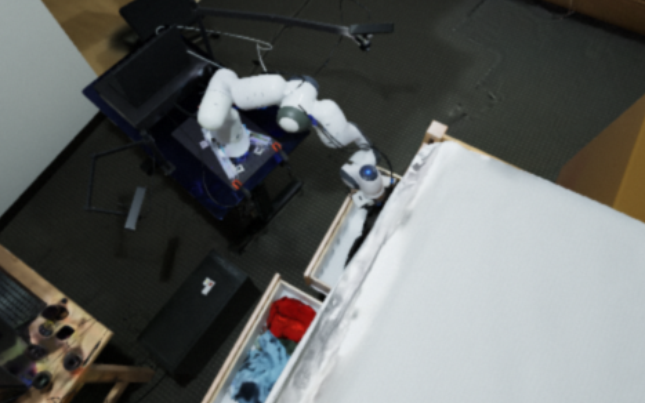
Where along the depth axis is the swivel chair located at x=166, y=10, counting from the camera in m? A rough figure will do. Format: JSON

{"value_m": 2.6}

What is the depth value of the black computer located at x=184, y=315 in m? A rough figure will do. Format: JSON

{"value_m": 1.9}

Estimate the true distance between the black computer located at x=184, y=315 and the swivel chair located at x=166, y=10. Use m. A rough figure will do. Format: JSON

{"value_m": 2.0}

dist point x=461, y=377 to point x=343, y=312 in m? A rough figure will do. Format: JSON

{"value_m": 0.3}

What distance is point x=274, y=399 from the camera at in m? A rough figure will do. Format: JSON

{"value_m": 1.2}

